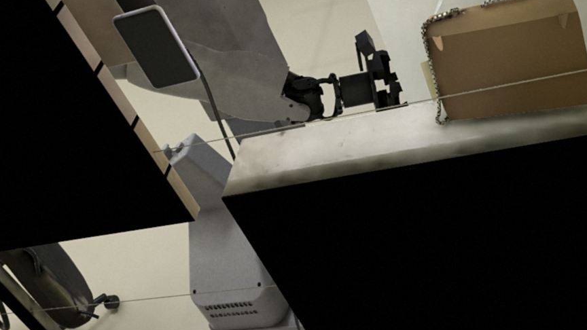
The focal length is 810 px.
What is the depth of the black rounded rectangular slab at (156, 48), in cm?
114.9
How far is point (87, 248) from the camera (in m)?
2.973
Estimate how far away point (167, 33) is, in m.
1.068
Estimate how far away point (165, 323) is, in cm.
251.0
